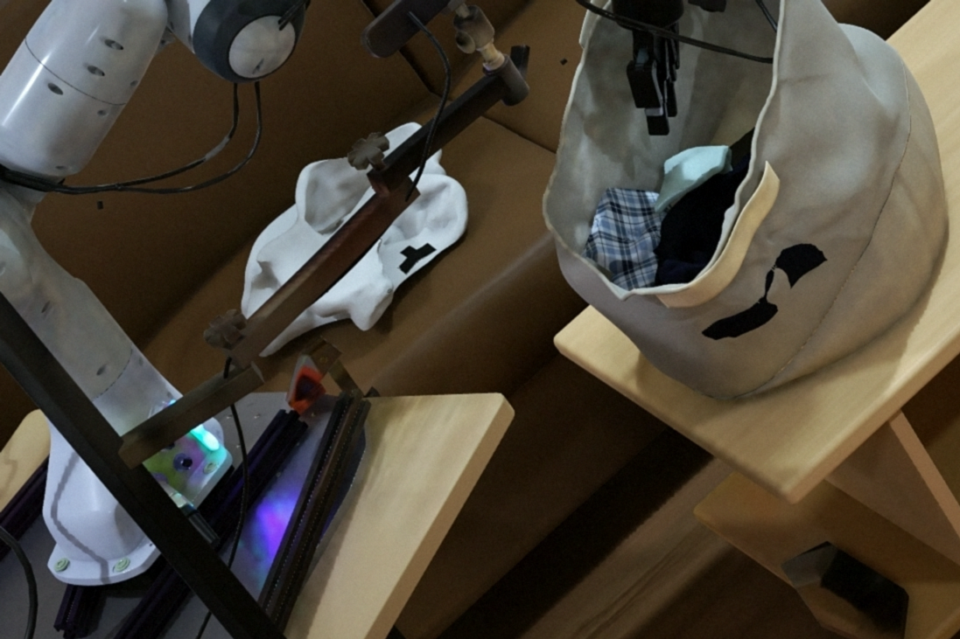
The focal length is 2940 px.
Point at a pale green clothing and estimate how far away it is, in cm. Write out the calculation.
Pixel: (711, 162)
Endpoints: (661, 187), (728, 147)
Apparent span = √((728 − 661)² + (187 − 147)²) = 78 px
Actual span ≈ 8.7 cm
Depth = focal length × actual span ÷ apparent span = 2940 × 8.7 ÷ 78 = 327.9 cm
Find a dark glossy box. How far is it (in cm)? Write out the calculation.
Pixel: (851, 604)
Endpoints: (829, 630), (868, 566)
Apparent span = √((868 − 829)² + (630 − 566)²) = 75 px
Actual span ≈ 9.0 cm
Depth = focal length × actual span ÷ apparent span = 2940 × 9.0 ÷ 75 = 352.8 cm
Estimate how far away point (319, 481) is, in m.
2.838
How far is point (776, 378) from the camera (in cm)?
316.0
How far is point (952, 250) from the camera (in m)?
3.211
